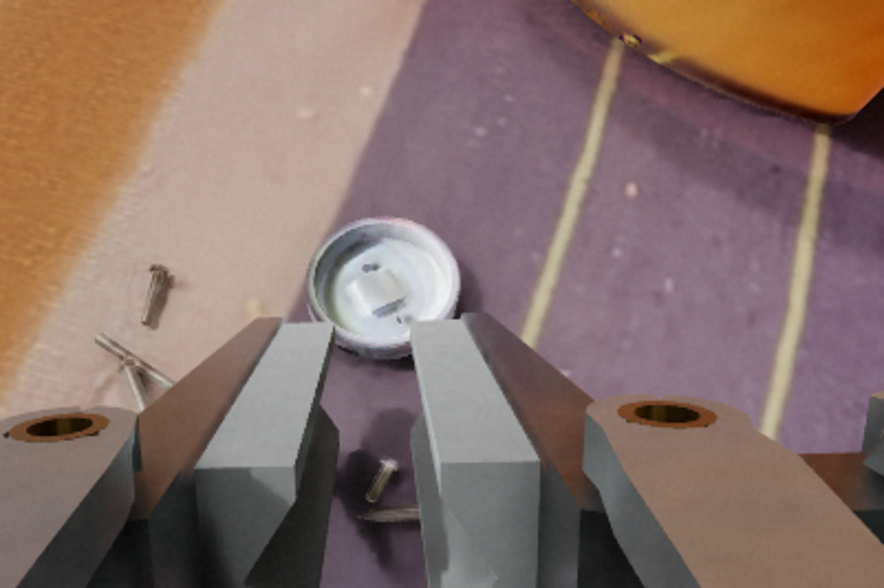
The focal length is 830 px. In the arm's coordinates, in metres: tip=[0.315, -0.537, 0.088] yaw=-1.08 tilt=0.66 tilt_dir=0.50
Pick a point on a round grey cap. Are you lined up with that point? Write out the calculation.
Round grey cap: at (386, 276)
Spot straight below the gripper: (376, 438)
Gap right in the image: about 0.002 m
Gap up in the image: about 0.029 m
Image right, in the arm's axes = (cos(yaw), sin(yaw)) = (cos(-1.08), sin(-1.08)) = (0.471, -0.882)
Image up, in the arm's axes = (-sin(yaw), cos(yaw)) = (0.882, 0.471)
Move = gap right * image right + gap up * image up = 0.002 * (0.471, -0.882) + 0.029 * (0.882, 0.471) = (0.027, 0.012) m
Target = tip + move = (0.315, -0.537) + (0.027, 0.012) = (0.342, -0.525) m
Length of the move = sqrt(0.027^2 + 0.012^2) = 0.030 m
Lined up (within 0.02 m)? 0.030 >= 0.02, so no
